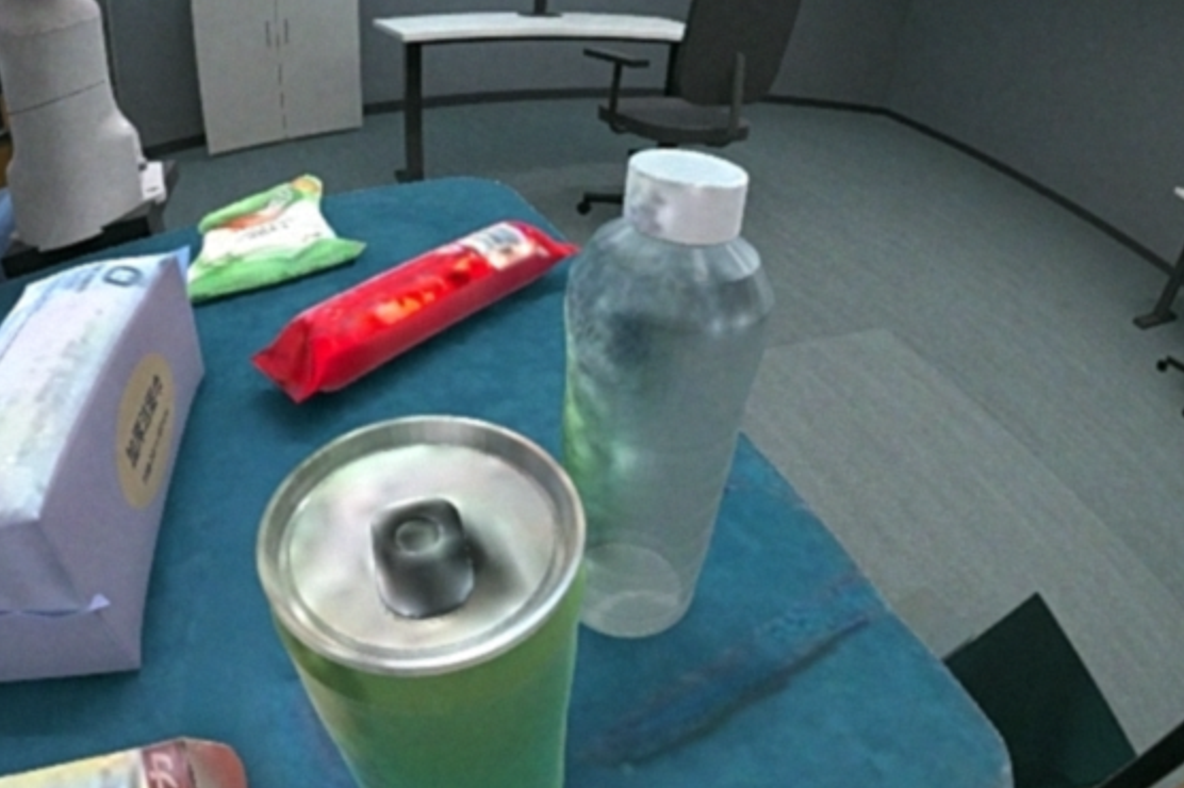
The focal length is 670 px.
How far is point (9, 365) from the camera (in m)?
0.20
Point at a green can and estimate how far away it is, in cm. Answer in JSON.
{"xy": [471, 667], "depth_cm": 9.1}
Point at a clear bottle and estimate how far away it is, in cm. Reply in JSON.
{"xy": [659, 386], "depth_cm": 17.2}
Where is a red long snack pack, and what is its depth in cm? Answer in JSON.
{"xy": [369, 337], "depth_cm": 34.1}
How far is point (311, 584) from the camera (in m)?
0.10
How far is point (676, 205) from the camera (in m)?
0.15
